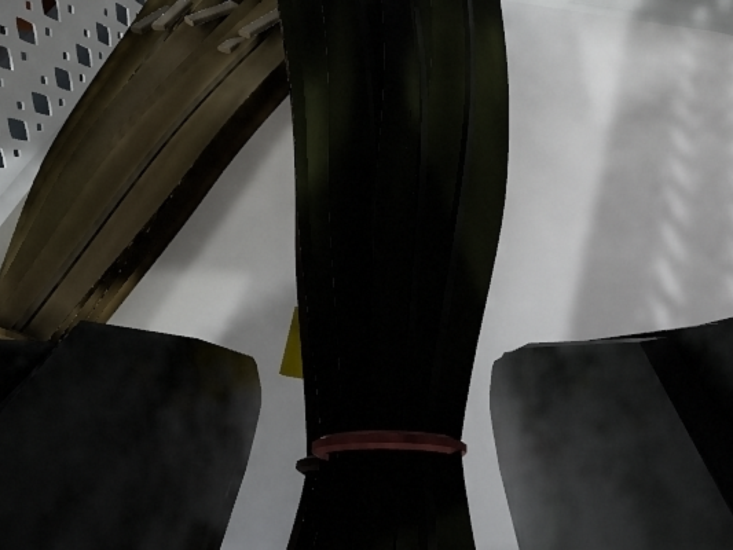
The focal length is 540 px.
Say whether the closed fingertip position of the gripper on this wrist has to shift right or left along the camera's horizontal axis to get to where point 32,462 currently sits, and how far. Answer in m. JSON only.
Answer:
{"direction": "left", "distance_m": 0.024}

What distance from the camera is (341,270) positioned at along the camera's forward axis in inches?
3.96

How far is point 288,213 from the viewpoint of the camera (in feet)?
0.516

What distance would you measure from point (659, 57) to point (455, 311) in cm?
13.7

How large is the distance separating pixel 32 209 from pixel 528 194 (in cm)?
13.6

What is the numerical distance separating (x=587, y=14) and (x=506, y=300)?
4.72 inches

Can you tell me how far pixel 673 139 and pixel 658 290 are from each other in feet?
0.176

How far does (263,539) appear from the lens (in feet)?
0.382

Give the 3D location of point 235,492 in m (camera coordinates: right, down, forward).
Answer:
(-0.020, 0.034, 0.085)

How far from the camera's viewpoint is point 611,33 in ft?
0.600

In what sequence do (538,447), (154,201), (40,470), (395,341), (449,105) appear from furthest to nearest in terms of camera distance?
(154,201)
(449,105)
(395,341)
(538,447)
(40,470)

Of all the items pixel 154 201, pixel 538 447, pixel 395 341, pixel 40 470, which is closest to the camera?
pixel 40 470

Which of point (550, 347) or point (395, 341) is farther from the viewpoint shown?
point (395, 341)

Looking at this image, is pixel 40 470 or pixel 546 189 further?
pixel 546 189

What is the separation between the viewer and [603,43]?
18.1 centimetres

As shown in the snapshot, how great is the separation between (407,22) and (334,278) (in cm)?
7.3

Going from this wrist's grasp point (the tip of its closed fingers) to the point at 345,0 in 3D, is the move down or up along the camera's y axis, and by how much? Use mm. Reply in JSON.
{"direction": "up", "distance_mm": 81}

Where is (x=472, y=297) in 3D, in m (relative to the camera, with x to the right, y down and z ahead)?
(0.020, 0.004, 0.101)

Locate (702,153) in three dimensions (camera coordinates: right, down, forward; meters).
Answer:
(0.100, -0.036, 0.155)

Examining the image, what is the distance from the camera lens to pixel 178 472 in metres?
0.064

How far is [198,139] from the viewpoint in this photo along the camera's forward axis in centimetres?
15.4

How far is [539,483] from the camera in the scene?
2.54 inches

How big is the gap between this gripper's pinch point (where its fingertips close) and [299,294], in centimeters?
4.0

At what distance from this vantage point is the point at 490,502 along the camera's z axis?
0.115 meters

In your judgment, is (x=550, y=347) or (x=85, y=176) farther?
(x=85, y=176)

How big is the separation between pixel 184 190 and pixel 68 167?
29mm

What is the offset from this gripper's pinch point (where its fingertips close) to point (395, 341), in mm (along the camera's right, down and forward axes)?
(5, -1, 1)
